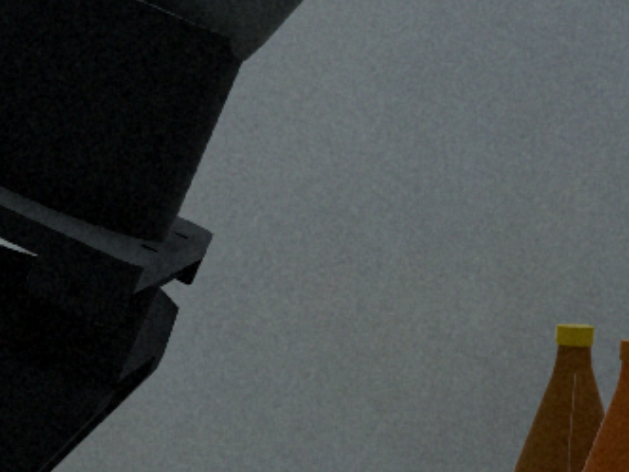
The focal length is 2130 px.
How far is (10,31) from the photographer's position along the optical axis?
425 millimetres

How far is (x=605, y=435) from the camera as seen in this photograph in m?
1.590

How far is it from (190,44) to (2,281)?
0.083m

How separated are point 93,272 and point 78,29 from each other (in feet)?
0.171

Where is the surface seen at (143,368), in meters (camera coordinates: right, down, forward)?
(-0.038, 0.030, 0.474)

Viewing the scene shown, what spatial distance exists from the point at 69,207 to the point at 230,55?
4.6 centimetres

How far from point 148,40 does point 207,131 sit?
29 mm

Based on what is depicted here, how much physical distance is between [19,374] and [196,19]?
80mm

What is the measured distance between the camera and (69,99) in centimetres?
42.1

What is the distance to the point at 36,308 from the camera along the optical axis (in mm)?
476

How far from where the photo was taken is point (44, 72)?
1.383 feet

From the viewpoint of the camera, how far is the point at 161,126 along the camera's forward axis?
429 millimetres

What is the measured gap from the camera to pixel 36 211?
41.2 cm

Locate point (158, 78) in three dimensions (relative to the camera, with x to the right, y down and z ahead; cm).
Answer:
(-3.1, -3.1, 42.4)

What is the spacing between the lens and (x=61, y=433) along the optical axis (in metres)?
0.413

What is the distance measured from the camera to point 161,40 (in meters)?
0.423

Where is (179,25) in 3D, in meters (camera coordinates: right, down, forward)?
(-0.027, -0.042, 0.423)
